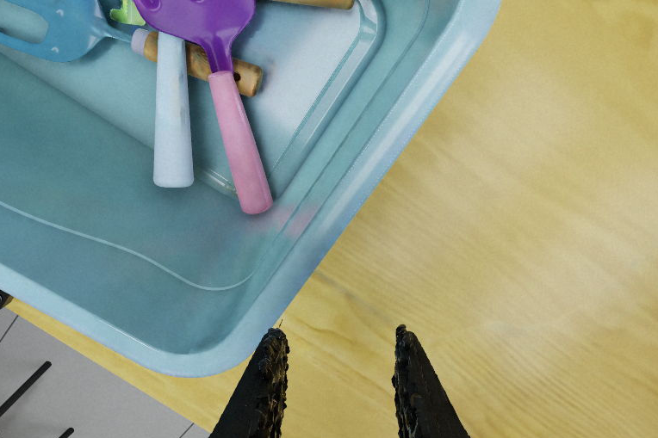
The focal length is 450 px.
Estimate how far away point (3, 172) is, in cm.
23.3
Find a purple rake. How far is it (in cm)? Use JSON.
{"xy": [202, 9], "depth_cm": 28.2}
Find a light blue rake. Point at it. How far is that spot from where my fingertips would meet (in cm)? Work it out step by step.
Where the fingertips would meet: at (339, 342), depth ≈ 12.2 cm
Light blue rake: at (177, 119), depth ≈ 28.9 cm
Forward = object depth − fingertip depth = 28.9 − 12.2 = 16.7 cm
Right of the fingertips ≈ -10.6 cm
Down from the fingertips ≈ -9.3 cm
Straight-line distance = √(forward² + right² + down²) = √(16.7² + (-10.6)² + (-9.3)²) = 21.9 cm
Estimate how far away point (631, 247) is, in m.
0.36
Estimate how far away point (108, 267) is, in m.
0.23
